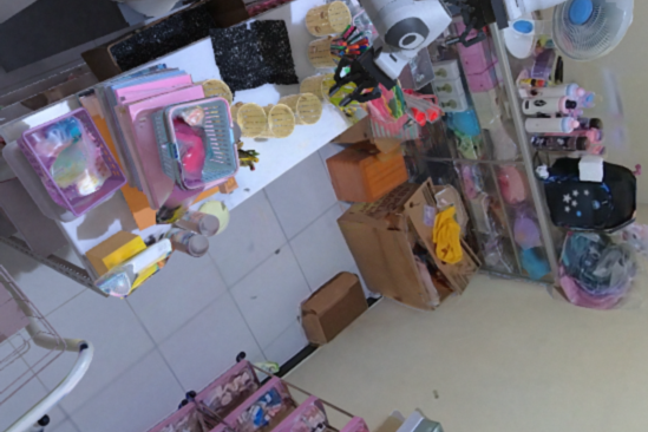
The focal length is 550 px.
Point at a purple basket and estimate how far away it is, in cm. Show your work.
Pixel: (95, 197)
Edge pixels: (48, 176), (103, 139)
Apparent size = √((103 − 48)² + (176 − 139)²) = 66 px
Real size ≈ 11.0 cm
Distance from the camera = focal length × real size ÷ apparent size = 550 × 11.0 ÷ 66 = 91.7 cm
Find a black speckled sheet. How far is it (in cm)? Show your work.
Pixel: (272, 44)
Edge pixels: (245, 22), (260, 86)
Apparent size = √((260 − 245)² + (86 − 22)²) = 66 px
Real size ≈ 16.3 cm
Distance from the camera = focal length × real size ÷ apparent size = 550 × 16.3 ÷ 66 = 135.8 cm
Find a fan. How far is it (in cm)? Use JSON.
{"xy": [576, 25], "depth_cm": 214.1}
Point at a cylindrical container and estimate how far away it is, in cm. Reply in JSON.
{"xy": [191, 244], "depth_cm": 118.7}
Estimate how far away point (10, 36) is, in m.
1.727
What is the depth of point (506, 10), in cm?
128.7
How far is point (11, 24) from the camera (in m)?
1.664
